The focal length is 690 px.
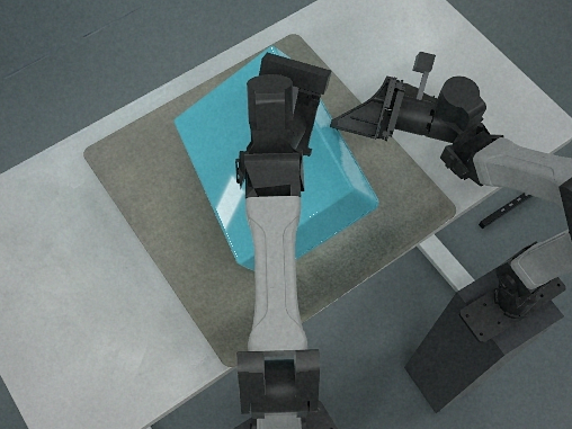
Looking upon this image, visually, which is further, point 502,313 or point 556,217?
point 556,217

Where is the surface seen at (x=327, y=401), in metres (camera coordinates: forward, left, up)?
(1.786, -0.107, -0.486)

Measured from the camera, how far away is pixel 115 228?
120.7 cm

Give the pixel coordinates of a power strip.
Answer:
(489, 219)

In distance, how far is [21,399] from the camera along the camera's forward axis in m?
1.076

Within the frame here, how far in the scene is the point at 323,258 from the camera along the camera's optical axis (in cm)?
118.2

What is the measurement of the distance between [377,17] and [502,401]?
1.036m

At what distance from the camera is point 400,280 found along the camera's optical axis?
193.4 cm

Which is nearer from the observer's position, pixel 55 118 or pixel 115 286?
pixel 115 286

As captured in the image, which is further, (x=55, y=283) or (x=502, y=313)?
(x=502, y=313)

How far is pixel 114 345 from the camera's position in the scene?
3.659 ft

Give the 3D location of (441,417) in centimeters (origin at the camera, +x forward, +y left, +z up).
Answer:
(177.2, -40.1, -52.2)

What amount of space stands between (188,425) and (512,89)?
1123 mm

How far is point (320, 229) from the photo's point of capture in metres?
1.084

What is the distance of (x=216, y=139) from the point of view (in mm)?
1146

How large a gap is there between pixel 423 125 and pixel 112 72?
142.2 cm

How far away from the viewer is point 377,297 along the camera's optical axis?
6.270 ft

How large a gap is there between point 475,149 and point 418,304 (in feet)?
2.976
